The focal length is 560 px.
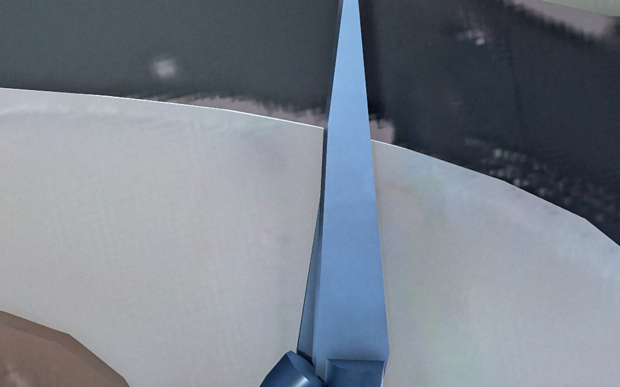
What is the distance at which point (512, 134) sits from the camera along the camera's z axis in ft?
0.559

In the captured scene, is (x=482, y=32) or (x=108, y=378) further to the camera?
(x=482, y=32)

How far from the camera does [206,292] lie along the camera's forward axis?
0.482 ft

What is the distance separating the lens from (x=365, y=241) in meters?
0.138

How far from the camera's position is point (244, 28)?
16.3 centimetres

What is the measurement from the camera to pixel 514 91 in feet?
0.553

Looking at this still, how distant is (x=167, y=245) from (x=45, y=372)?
0.044m

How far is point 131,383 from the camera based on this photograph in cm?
14.9

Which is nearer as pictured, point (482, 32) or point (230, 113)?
point (230, 113)

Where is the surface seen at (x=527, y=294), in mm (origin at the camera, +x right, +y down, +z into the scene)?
(58, 27, 150)

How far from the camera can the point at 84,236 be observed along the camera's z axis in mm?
145

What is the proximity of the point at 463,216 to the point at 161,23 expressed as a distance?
101 mm

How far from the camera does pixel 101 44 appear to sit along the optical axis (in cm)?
16.2

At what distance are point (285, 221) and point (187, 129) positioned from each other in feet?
0.112

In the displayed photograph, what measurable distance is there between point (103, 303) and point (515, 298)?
10.9cm

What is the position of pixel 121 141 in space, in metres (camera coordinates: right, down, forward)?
(-0.048, -0.013, 0.142)
